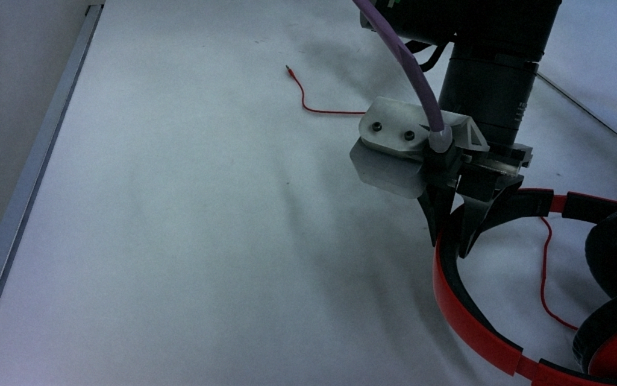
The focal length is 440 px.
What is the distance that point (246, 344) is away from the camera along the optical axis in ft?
1.152

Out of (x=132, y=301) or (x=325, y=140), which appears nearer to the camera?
(x=132, y=301)

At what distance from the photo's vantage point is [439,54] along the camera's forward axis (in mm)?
298

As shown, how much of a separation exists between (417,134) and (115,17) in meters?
0.831

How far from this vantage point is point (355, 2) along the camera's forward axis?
0.700 ft

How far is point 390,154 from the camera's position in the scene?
0.784 feet

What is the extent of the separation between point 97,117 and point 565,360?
1.956 ft

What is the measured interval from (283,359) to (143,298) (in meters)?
0.136

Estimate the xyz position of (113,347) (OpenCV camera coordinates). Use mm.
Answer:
(-155, 123, 349)

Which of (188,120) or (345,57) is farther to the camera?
(345,57)

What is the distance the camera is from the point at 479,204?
0.954 ft

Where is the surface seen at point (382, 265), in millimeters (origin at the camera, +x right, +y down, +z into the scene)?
(69, 67, 410)

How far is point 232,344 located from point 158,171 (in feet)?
0.804

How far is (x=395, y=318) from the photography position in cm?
36.8

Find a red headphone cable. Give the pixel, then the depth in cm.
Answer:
[544,276], 39.5 cm

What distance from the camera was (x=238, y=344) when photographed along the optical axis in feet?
1.152

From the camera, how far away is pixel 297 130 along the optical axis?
57.5 centimetres

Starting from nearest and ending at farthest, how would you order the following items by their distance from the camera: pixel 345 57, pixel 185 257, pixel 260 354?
pixel 260 354 → pixel 185 257 → pixel 345 57
